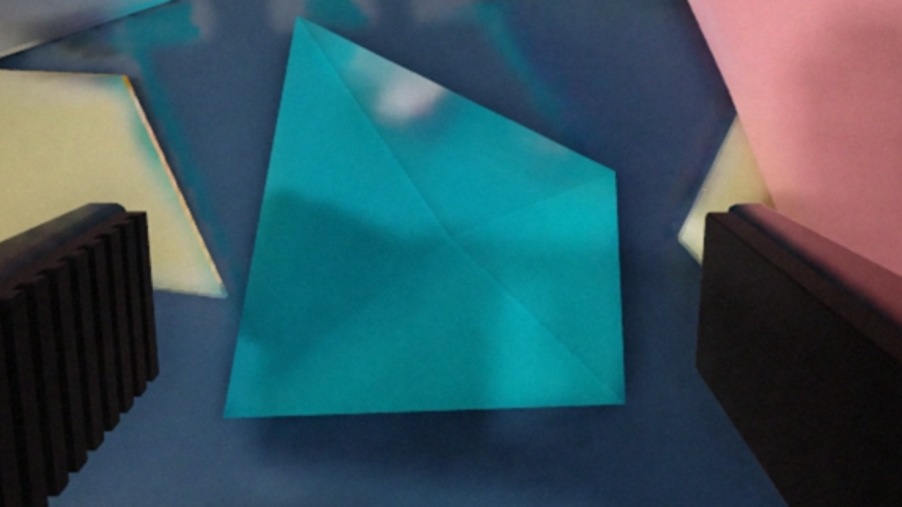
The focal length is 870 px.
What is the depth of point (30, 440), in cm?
7.4
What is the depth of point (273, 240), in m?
0.13
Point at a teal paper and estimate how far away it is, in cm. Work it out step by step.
Pixel: (463, 254)
Edges: (259, 217), (616, 204)
Apparent size = sqrt((616 - 259)^2 + (217 - 204)^2) = 357 px
Physical size: about 5.6 cm
Distance = focal length * physical size / apparent size = 870 * 5.6 / 357 = 13.6 cm
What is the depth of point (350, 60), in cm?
14.0
